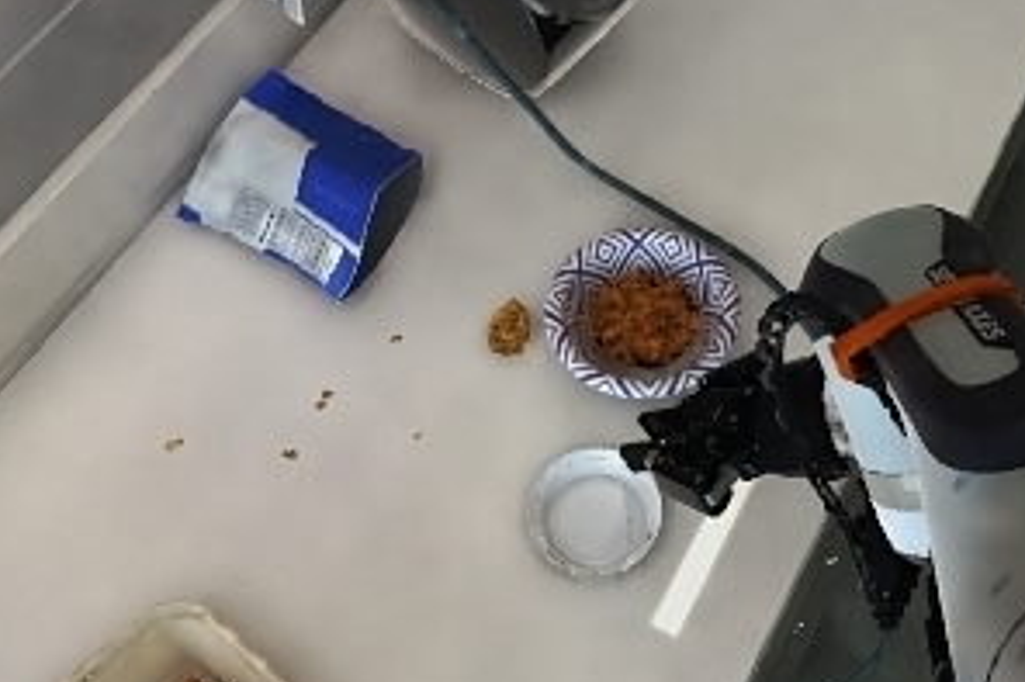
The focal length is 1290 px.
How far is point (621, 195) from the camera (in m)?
1.06
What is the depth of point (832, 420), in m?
0.74
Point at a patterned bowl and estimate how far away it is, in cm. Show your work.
Pixel: (663, 327)
Edges: (543, 311), (741, 311)
Apparent span = 741 - 543 = 198 px
Actual span ≈ 14.8 cm
Distance from the camera = focal length * actual span / apparent span = 1290 * 14.8 / 198 = 96.4 cm
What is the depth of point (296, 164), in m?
1.01
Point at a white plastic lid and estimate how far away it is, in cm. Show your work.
Pixel: (597, 489)
Edges: (529, 510), (660, 510)
Apparent span = 660 - 529 = 131 px
Actual span ≈ 9.2 cm
Distance from the camera = focal length * actual span / apparent span = 1290 * 9.2 / 131 = 90.6 cm
